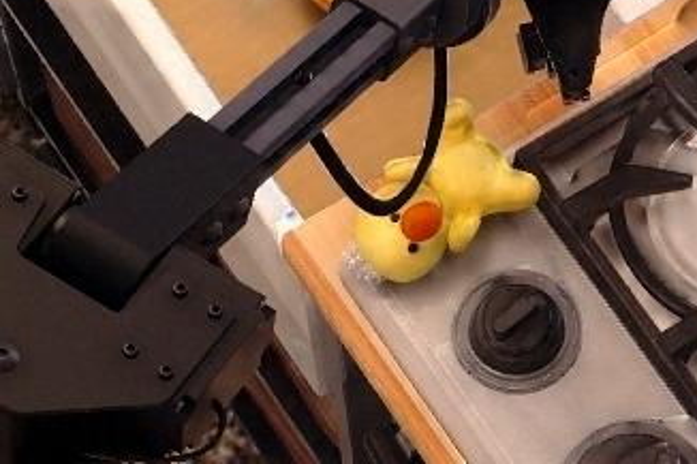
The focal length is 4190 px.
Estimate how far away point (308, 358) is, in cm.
170.4
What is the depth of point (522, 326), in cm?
156.6
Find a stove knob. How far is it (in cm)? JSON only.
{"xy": [524, 341], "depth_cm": 156.4}
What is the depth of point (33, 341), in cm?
116.9
